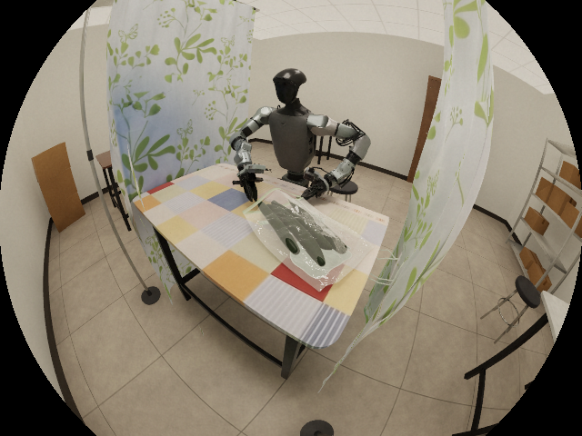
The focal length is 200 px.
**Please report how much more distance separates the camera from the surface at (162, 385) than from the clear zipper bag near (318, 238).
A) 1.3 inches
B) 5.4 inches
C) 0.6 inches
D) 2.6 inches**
B

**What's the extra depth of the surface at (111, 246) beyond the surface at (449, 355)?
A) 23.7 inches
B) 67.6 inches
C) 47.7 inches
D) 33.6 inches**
A

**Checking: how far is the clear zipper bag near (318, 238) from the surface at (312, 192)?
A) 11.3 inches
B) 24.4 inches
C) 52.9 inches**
A

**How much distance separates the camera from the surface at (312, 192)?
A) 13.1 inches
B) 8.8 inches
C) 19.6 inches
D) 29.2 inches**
D

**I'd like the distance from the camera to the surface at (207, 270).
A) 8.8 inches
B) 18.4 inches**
B

